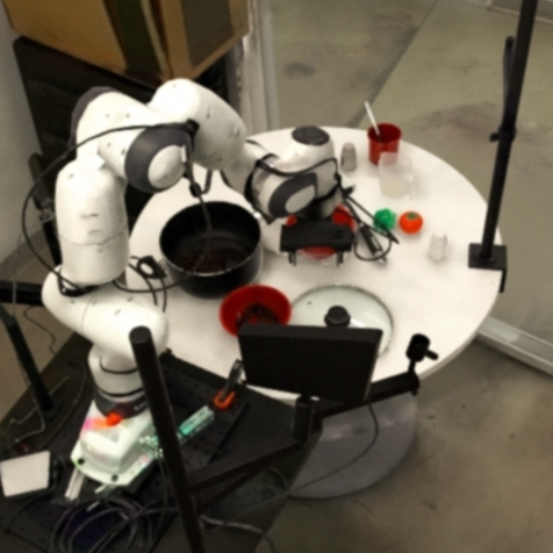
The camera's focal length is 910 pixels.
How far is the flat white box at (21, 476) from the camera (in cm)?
180.1
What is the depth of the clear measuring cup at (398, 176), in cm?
228.6
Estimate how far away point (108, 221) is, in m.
1.383
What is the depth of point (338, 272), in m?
2.170
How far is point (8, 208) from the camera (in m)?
3.178
